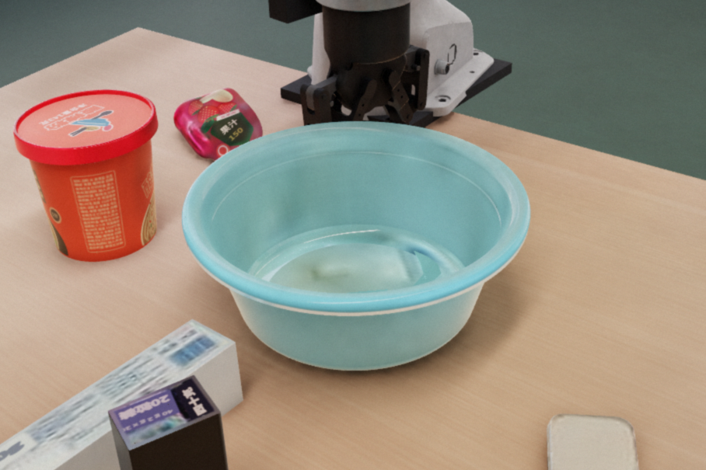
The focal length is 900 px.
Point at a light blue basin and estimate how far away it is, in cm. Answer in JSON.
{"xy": [421, 241], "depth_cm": 72.7}
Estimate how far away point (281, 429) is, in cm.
56.5
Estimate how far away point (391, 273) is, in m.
0.697
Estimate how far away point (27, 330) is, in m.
0.665
